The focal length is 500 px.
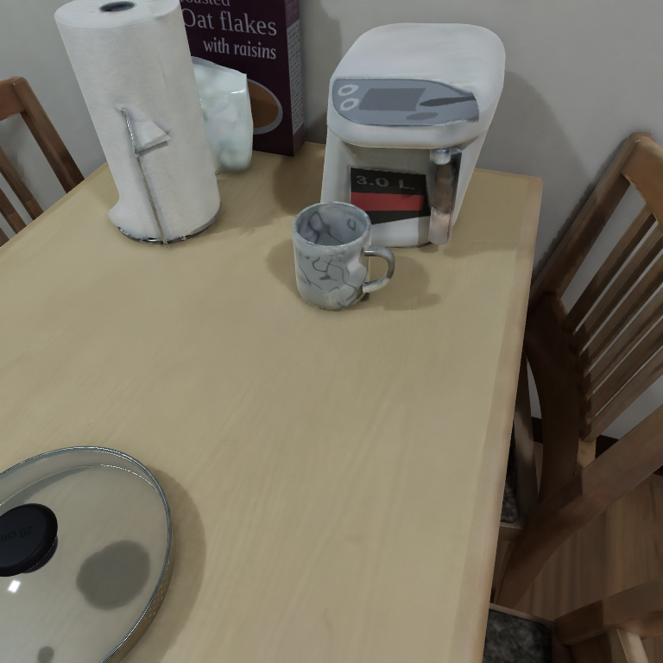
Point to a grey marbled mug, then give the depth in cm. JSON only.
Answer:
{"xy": [337, 283], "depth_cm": 60.7}

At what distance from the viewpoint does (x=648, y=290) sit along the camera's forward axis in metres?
0.689

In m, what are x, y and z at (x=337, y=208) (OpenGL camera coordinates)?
(0.007, 0.155, -0.634)

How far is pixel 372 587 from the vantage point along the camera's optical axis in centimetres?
42.5

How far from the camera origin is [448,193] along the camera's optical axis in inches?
24.86

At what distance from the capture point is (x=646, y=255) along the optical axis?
702 mm

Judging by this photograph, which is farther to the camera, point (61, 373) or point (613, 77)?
point (613, 77)

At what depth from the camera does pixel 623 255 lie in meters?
0.761

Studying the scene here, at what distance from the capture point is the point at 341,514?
1.533 feet

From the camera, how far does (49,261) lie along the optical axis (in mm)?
725

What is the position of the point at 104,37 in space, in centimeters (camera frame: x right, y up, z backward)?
(-24.8, 32.1, -54.9)

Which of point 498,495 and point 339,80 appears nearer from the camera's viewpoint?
point 498,495

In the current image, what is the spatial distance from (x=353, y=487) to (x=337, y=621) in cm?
11.6

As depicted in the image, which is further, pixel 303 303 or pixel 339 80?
pixel 303 303

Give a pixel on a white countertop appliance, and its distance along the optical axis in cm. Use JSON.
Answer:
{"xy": [413, 188], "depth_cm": 66.2}

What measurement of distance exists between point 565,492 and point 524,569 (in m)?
0.265

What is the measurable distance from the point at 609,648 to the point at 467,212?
0.603m

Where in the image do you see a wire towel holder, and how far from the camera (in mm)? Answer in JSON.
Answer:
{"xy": [123, 111], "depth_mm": 601}

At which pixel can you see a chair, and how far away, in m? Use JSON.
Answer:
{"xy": [585, 486], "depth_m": 0.637}

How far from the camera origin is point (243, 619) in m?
0.411

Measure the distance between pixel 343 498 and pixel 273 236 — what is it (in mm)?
421
